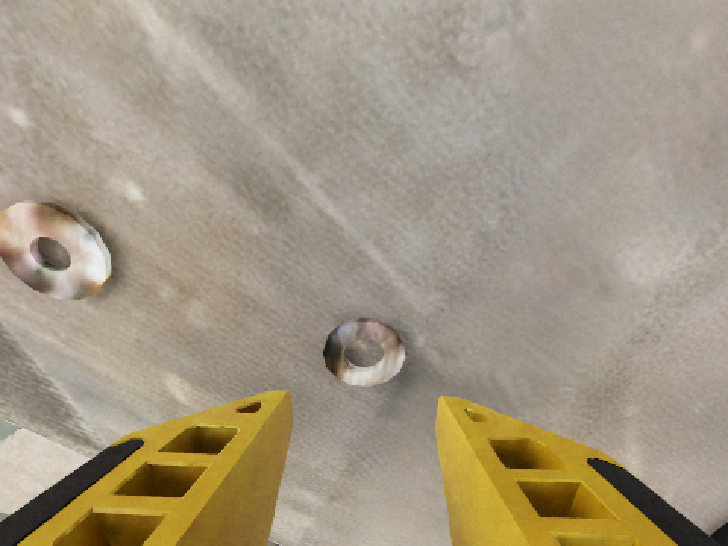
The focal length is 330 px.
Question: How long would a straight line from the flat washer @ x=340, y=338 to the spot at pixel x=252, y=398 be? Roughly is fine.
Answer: 0.03 m

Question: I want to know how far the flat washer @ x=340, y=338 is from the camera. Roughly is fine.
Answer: 0.10 m

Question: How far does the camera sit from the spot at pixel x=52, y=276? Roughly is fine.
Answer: 0.10 m

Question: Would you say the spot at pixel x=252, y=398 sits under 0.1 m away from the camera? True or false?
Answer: true

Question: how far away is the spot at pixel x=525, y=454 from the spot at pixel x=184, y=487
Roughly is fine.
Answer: 0.07 m

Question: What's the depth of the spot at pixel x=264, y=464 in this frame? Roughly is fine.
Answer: 0.07 m

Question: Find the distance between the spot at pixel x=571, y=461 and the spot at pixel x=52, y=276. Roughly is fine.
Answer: 0.14 m

